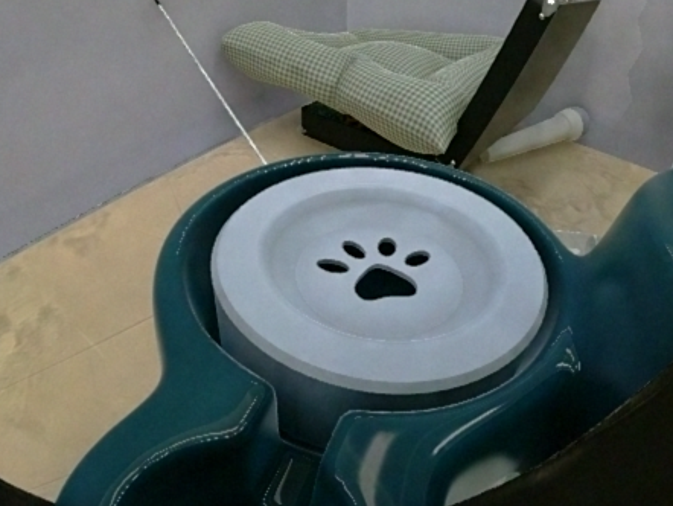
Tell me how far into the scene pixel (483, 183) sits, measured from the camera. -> 14.4 cm.
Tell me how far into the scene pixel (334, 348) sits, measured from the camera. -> 8.9 cm.
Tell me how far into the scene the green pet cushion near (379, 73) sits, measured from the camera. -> 45.3 cm.
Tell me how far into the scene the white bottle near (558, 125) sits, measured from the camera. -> 58.9 cm.
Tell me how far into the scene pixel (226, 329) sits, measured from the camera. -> 10.2 cm.
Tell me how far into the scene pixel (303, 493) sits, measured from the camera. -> 8.7 cm.
